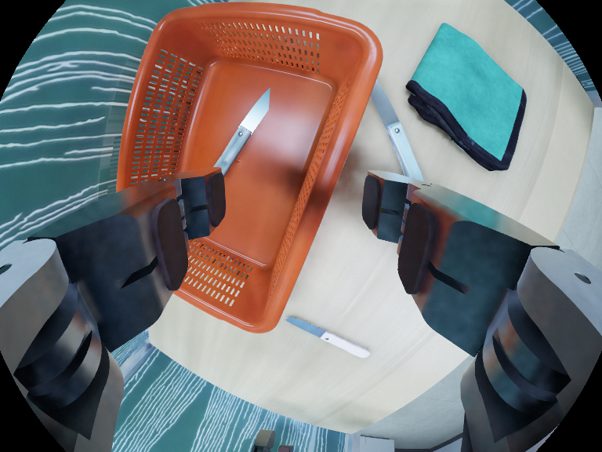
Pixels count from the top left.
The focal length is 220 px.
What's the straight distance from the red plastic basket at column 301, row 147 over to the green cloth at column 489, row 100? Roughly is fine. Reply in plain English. A straight line from the red plastic basket at column 301, row 147 to the green cloth at column 489, row 100 would be 10 in long.
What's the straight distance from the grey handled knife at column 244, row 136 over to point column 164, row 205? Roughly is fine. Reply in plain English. A straight line from the grey handled knife at column 244, row 136 to point column 164, row 205 would be 9 in long.
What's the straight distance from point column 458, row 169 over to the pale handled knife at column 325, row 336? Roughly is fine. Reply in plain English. A straight line from point column 458, row 169 to the pale handled knife at column 325, row 336 would be 13 in long.
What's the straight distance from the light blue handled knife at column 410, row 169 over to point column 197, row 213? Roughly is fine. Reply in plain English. A straight line from the light blue handled knife at column 410, row 169 to point column 197, row 213 would be 10 in long.
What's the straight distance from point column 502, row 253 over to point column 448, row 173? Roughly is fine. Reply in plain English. A straight line from point column 502, row 253 to point column 448, row 173 would be 11 in long.
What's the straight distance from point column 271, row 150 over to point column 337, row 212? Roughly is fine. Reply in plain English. A straight line from point column 271, row 150 to point column 337, row 212 would be 5 in long.
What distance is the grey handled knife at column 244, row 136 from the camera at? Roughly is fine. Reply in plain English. The grey handled knife at column 244, row 136 appears at a camera distance of 11 in.
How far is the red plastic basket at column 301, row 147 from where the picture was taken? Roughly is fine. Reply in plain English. Measured from the camera, the red plastic basket at column 301, row 147 is 11 in away.
